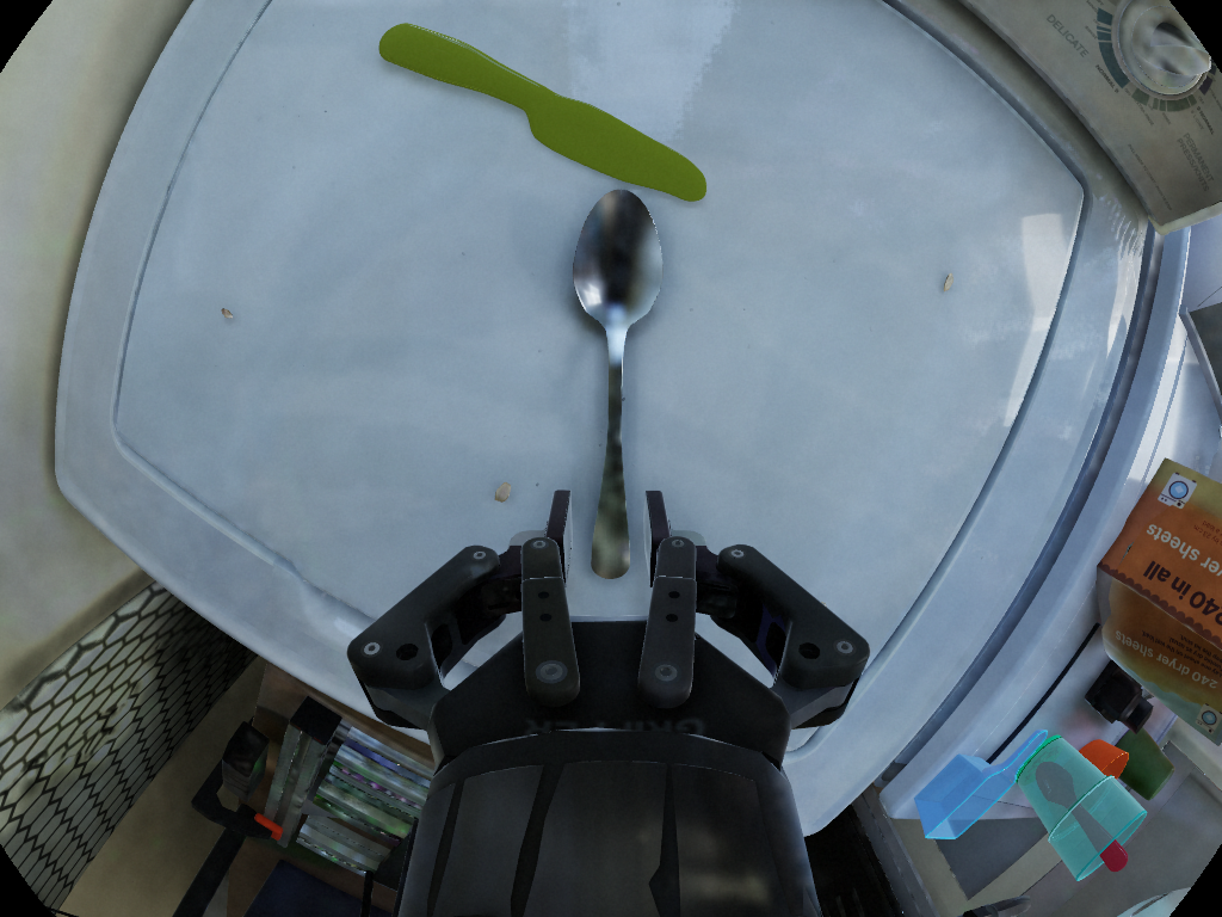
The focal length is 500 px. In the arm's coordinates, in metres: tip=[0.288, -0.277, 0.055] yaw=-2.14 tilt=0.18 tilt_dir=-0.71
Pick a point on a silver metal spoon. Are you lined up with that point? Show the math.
Silver metal spoon: at (623, 241)
Where the gripper would land: (608, 501)
Gap right in the image ≈ 0.006 m
Gap up in the image ≈ 0.108 m
Image right, in the arm's axes = (cos(yaw), sin(yaw)) = (cos(-2.14), sin(-2.14)) = (-0.539, -0.842)
Image up, in the arm's axes = (-sin(yaw), cos(yaw)) = (0.842, -0.539)
Move = gap right × image right + gap up × image up = 0.006 × (-0.539, -0.842) + 0.108 × (0.842, -0.539) = (0.088, -0.063) m
Target = tip + move = (0.288, -0.277) + (0.088, -0.063) = (0.376, -0.340) m
Length of the move = √(0.088² + (-0.063)²) = 0.108 m
Lined up (within 0.02 m)? 0.108 ≥ 0.02, so no
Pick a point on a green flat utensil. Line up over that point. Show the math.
Green flat utensil: at (411, 44)
Where the gripper would land: (608, 501)
Gap right in the image ≈ -0.091 m
Gap up in the image ≈ 0.214 m
Image right, in the arm's axes = (cos(yaw), sin(yaw)) = (cos(-2.14), sin(-2.14)) = (-0.539, -0.842)
Image up, in the arm's axes = (-sin(yaw), cos(yaw)) = (0.842, -0.539)
Move = gap right × image right + gap up × image up = -0.091 × (-0.539, -0.842) + 0.214 × (0.842, -0.539) = (0.229, -0.039) m
Target = tip + move = (0.288, -0.277) + (0.229, -0.039) = (0.517, -0.316) m
Length of the move = √(0.229² + (-0.039)²) = 0.232 m
Lined up before the move (within 0.02 m)? 0.232 ≥ 0.02, so no
